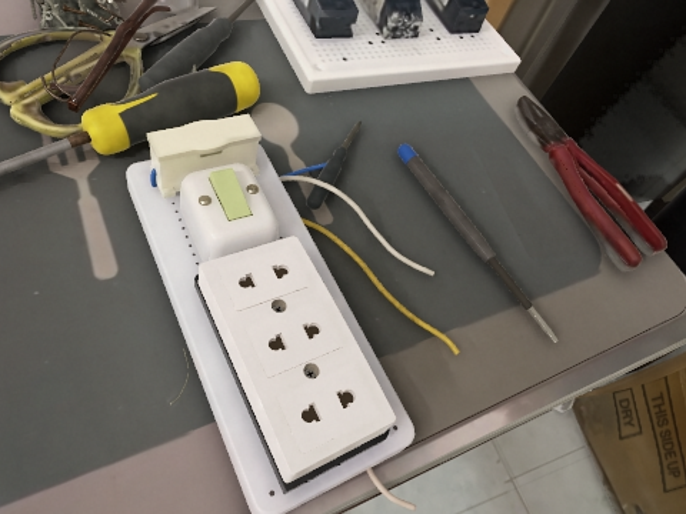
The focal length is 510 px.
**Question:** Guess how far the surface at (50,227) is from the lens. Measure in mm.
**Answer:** 313 mm.

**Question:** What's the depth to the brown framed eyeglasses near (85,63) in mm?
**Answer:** 357 mm.

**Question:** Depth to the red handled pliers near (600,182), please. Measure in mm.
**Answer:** 442 mm.

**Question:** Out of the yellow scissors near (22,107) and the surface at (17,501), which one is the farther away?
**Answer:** The yellow scissors near (22,107).

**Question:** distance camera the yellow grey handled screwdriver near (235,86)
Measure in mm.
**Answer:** 376 mm.

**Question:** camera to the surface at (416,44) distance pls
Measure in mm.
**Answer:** 490 mm.

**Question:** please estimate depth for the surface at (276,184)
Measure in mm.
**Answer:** 352 mm.

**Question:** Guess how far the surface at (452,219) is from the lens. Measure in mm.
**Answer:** 386 mm.

